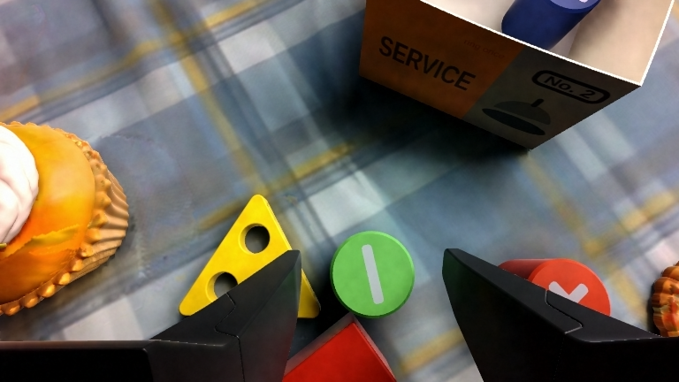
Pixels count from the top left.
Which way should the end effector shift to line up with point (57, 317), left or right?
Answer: left
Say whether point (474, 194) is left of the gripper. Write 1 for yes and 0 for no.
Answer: 0
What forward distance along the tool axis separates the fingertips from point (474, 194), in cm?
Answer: 4.1 cm
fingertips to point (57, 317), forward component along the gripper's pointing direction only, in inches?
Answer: 0.6 in
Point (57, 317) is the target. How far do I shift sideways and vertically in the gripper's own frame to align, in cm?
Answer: left: 12.4 cm, down: 3.3 cm
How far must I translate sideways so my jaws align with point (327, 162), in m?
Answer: left: 0.016 m
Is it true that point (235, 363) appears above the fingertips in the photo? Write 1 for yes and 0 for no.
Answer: 0
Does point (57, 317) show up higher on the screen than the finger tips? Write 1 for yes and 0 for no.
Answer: 0
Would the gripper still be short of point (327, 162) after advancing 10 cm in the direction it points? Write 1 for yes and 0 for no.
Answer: 0
